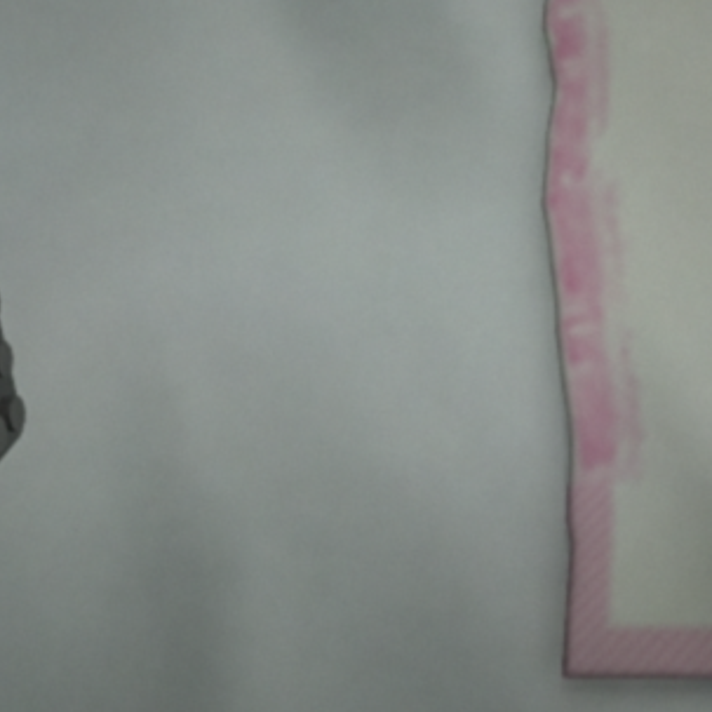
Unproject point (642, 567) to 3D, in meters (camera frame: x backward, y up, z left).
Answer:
(-0.175, -0.037, -0.050)

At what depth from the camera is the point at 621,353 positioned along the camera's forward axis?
0.636ft

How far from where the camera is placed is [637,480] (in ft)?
0.597

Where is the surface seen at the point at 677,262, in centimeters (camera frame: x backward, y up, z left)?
(-20.1, 1.9, -6.3)

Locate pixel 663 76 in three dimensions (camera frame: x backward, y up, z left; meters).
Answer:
(-0.221, 0.060, -0.066)

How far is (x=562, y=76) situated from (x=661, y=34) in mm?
24

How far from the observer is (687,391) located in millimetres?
188

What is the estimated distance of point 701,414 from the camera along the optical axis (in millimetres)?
186

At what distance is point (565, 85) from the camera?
0.735ft

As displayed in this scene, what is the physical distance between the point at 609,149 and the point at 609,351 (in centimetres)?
4.7

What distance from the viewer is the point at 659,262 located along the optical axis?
7.93 inches

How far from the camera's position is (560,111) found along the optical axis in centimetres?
22.1

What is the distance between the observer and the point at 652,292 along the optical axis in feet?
0.652

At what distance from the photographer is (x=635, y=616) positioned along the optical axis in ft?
0.561
